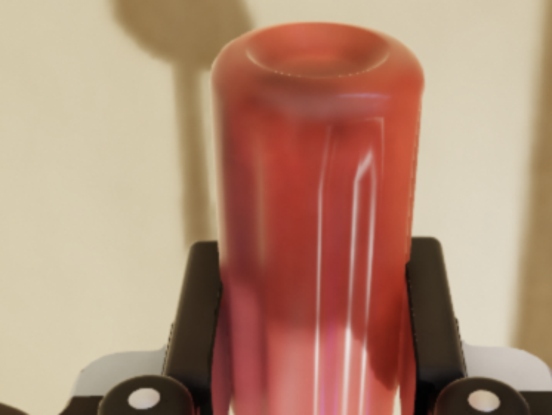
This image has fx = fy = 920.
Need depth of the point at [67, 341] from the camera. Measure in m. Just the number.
0.258
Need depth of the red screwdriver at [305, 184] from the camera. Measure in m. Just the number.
0.121
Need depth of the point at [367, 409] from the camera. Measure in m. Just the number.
0.145
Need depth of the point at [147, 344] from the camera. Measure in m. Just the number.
0.258
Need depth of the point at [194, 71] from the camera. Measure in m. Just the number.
0.218
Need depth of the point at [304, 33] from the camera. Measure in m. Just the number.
0.136
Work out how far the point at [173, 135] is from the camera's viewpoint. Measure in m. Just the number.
0.226
